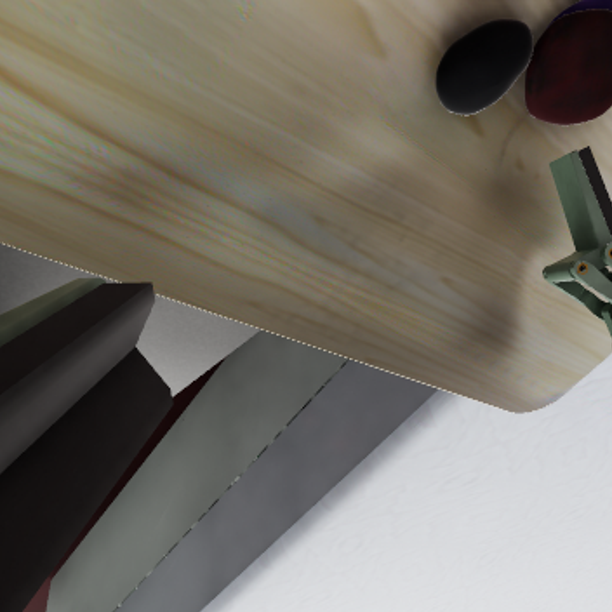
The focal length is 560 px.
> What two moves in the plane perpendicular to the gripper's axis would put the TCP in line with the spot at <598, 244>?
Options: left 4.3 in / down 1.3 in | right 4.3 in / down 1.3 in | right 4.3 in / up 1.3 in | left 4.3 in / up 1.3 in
right 4.3 in / down 1.3 in
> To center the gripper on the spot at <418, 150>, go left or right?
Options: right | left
right
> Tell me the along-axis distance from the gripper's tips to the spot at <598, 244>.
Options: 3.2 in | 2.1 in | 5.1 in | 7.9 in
7.9 in
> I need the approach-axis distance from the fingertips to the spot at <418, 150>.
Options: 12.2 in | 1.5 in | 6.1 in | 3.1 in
12.2 in
